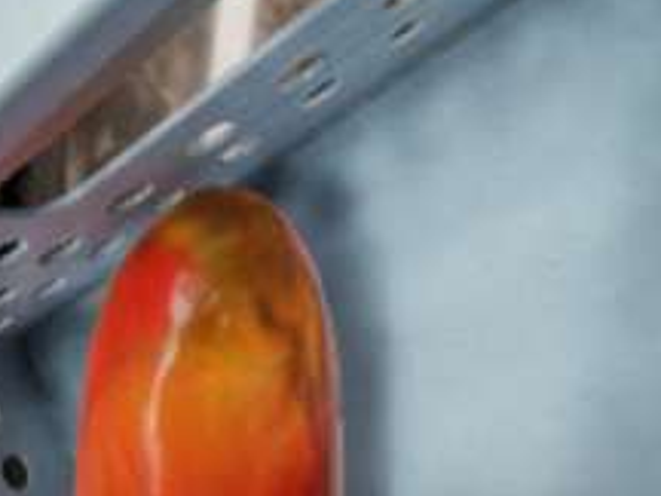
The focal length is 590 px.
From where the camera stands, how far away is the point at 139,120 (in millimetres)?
128

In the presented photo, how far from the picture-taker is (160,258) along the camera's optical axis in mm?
87

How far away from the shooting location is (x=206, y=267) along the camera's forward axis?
86 millimetres

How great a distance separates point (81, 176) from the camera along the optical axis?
0.131 meters

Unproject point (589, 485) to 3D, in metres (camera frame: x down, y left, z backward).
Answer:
(0.044, -0.043, -0.125)

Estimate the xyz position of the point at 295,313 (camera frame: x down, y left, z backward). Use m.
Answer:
(0.010, 0.008, -0.092)

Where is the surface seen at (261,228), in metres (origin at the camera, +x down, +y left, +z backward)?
(-0.003, 0.013, -0.093)

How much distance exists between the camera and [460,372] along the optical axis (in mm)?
125

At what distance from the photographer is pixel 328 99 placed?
0.352 ft

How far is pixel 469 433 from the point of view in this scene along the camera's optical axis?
0.413ft

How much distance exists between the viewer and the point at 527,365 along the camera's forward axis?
0.124 metres

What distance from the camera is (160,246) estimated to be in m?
0.089
